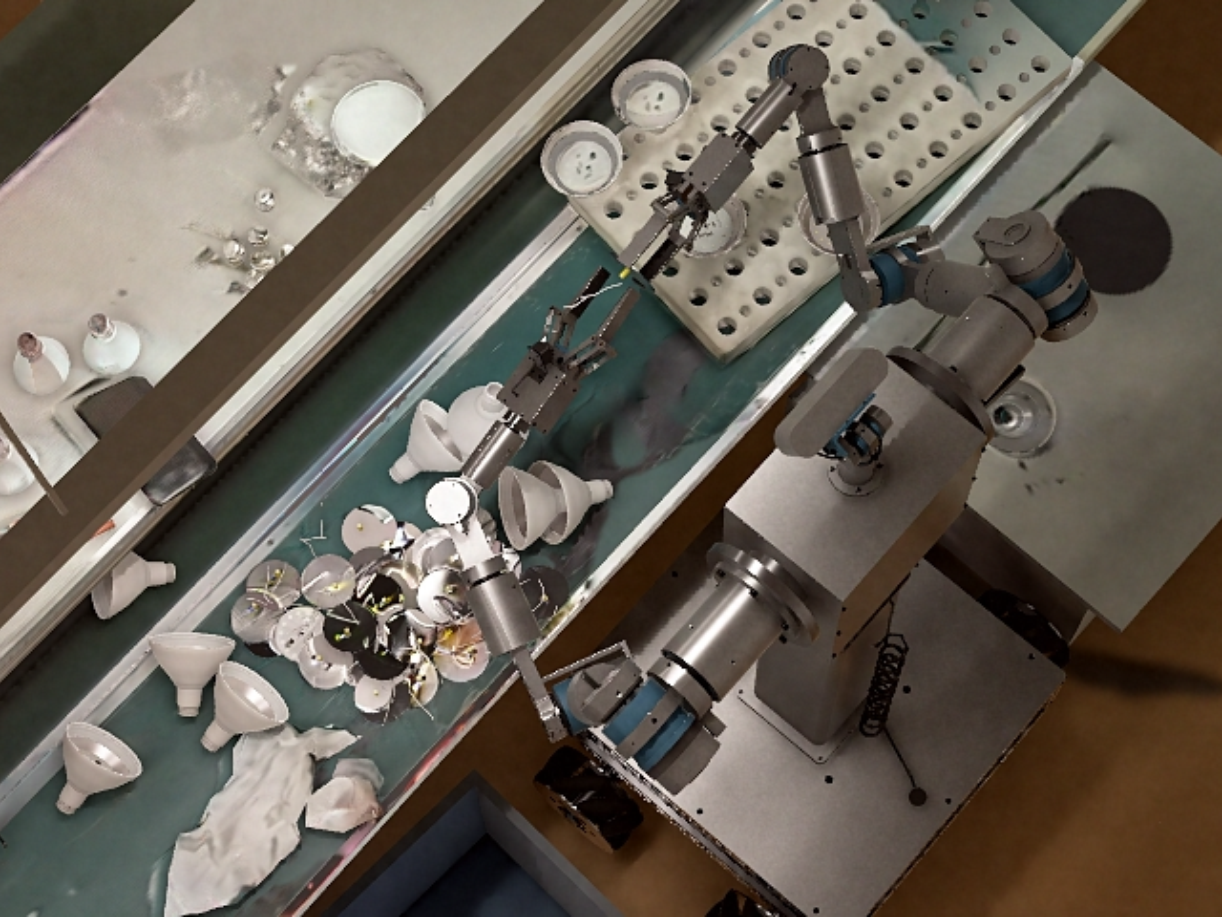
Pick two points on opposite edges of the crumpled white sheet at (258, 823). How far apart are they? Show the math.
True size ≈ 13.4 cm
Opposite edges: (214, 796), (295, 846)
Size in pixels = √((295 − 214)² + (846 − 796)²) = 95 px
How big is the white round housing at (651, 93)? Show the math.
True size ≈ 11.6 cm
Opposite edges: (624, 122), (679, 66)
Size in pixels = √((679 − 624)² + (122 − 66)²) = 78 px
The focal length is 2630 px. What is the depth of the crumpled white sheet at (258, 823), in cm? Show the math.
Distance = focal length × true size / size in pixels = 2630 × 13.4 / 95 = 371.0 cm
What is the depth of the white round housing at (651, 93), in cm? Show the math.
Distance = focal length × true size / size in pixels = 2630 × 11.6 / 78 = 391.1 cm
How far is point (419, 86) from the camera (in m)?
3.532
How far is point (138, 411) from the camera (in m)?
2.381
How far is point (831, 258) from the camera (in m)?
3.839
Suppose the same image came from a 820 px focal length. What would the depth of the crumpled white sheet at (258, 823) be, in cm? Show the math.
Distance = focal length × true size / size in pixels = 820 × 13.4 / 95 = 115.7 cm
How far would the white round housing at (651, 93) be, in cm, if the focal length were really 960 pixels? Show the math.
Distance = focal length × true size / size in pixels = 960 × 11.6 / 78 = 142.8 cm
